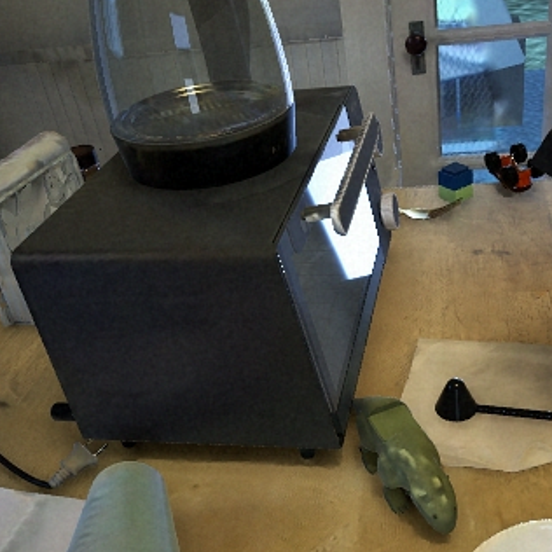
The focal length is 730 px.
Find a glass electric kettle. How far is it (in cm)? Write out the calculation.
Pixel: (182, 121)
Edge pixels: (99, 89), (286, 62)
Span in pixels = √((286 - 99)² + (89 - 62)²) = 189 px
Real span ≈ 14.6 cm
Distance = focal length · real span / span in pixels = 730 · 14.6 / 189 = 56.4 cm
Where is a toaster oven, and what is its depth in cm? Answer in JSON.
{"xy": [203, 310], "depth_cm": 52.0}
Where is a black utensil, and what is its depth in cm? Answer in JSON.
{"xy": [453, 397], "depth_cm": 61.4}
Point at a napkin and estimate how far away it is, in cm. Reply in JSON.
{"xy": [533, 383], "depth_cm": 64.7}
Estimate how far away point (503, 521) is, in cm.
53.1
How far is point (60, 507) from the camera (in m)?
0.589
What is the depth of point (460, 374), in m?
0.670
